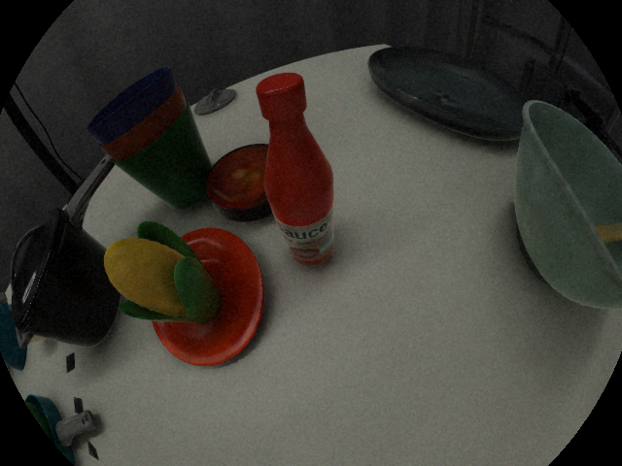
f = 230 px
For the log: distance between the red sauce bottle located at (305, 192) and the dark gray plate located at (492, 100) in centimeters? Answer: 37.4 centimetres
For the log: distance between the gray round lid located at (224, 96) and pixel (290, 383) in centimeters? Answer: 37.1 centimetres
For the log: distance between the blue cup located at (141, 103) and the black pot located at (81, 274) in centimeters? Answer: 13.3 centimetres
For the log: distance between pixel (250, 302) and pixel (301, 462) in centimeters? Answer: 10.8 centimetres
